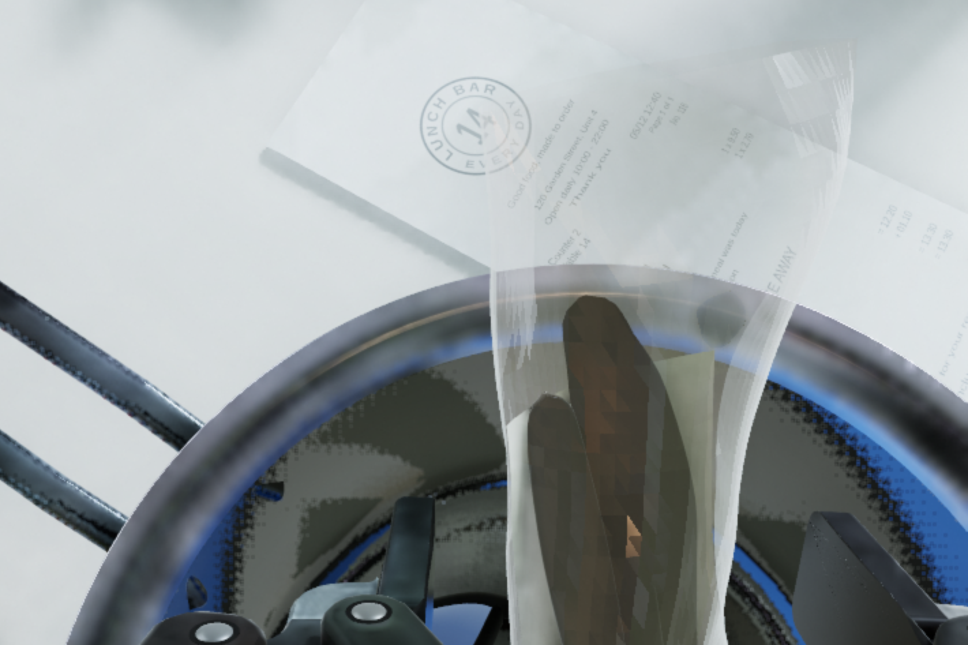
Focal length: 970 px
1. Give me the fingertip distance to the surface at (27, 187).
21.4 centimetres
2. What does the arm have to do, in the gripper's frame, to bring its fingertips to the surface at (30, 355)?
left: 14.8 centimetres, up: 0.3 centimetres, forward: 10.9 centimetres
